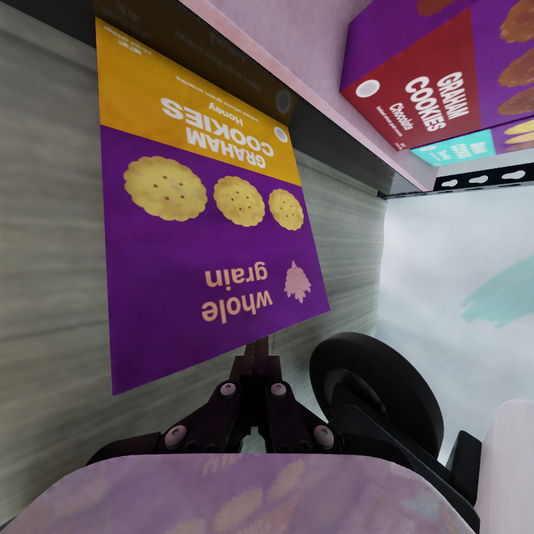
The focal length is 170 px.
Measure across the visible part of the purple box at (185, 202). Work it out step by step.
True size: about 13.4 cm
Edges: (103, 206), (303, 197)
Size in the image = sqrt((303 - 103)^2 + (206 - 197)^2) = 200 px
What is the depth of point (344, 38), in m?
0.131
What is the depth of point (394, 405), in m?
0.230
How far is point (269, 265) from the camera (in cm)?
11.5
